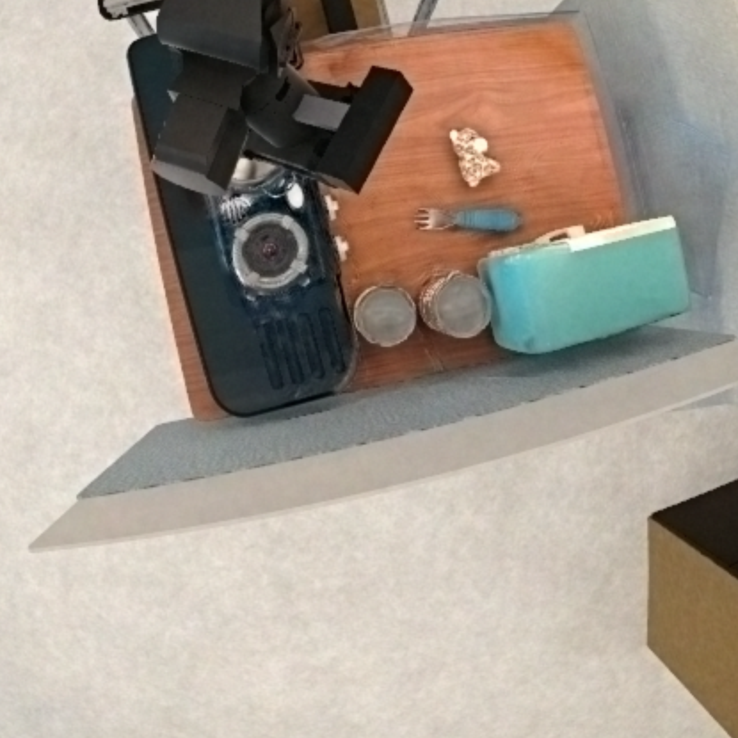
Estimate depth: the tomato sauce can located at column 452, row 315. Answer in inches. 24.4
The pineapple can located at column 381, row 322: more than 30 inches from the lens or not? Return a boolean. False
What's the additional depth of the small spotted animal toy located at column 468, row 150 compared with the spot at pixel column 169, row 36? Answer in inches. 13.8
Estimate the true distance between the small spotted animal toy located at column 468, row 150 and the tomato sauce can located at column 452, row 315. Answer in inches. 7.8
